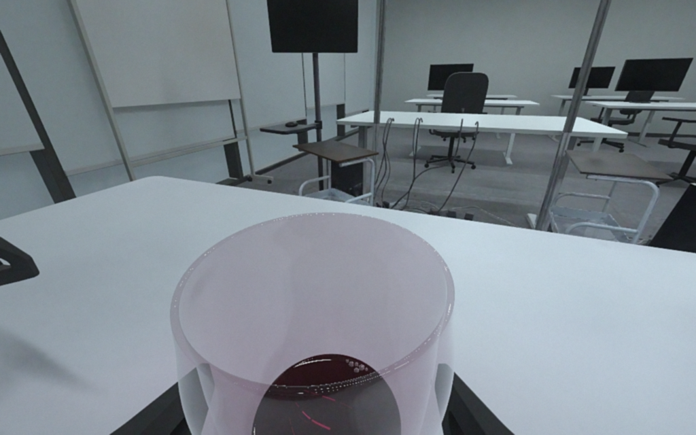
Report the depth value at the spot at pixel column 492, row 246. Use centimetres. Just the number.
45
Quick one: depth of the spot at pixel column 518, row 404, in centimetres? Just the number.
23
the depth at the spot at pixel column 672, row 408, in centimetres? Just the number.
23
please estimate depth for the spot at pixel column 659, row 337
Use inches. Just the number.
11
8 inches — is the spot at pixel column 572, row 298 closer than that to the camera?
no
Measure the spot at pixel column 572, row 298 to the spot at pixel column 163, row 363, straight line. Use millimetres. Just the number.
456
